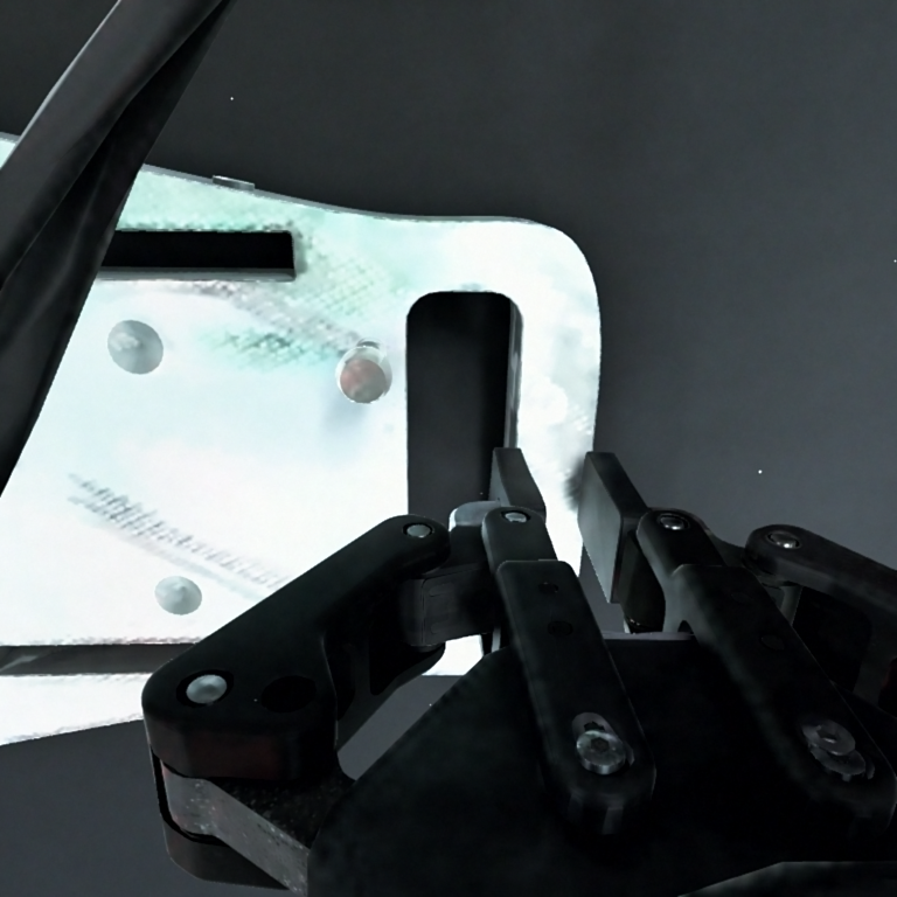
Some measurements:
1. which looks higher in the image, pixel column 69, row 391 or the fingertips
pixel column 69, row 391
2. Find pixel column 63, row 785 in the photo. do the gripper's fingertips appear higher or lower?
higher
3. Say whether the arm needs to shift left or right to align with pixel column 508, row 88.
left
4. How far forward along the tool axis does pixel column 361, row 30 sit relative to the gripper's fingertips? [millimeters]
22 mm
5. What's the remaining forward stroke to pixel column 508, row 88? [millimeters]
23 mm
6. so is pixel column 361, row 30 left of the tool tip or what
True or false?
true
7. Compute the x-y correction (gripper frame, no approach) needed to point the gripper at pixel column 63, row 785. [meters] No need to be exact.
left 0.16 m; down 0.13 m
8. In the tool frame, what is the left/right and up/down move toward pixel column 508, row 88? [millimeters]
left 12 mm; up 93 mm
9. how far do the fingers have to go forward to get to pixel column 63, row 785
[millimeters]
21 mm
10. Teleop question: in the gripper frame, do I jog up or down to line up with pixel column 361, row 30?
up
